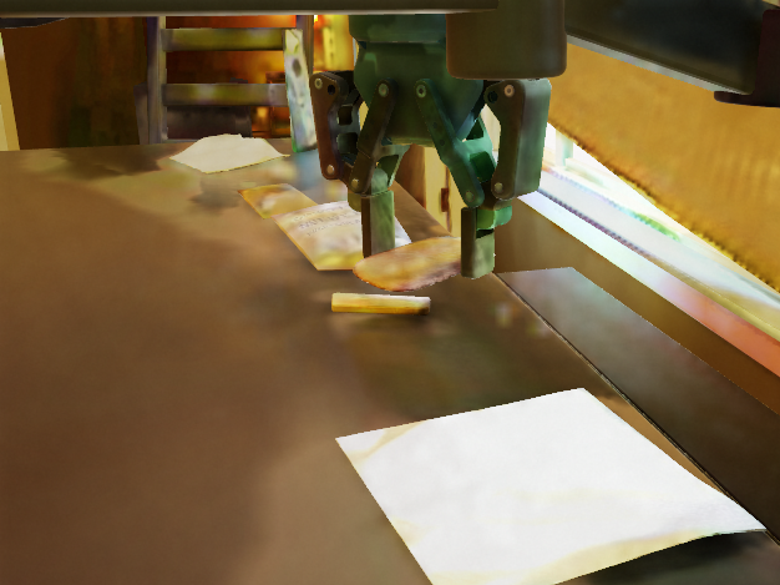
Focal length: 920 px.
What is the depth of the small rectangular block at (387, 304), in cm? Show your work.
Physical size ≈ 8.6 cm
Edge pixels: (331, 302), (429, 306)
Size in pixels = √((429 − 331)² + (306 − 302)²) = 98 px
Depth = focal length × physical size / size in pixels = 920 × 8.6 / 98 = 80.7 cm
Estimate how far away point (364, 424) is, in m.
0.562
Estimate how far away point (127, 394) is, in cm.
61.3
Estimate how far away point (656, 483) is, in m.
0.477
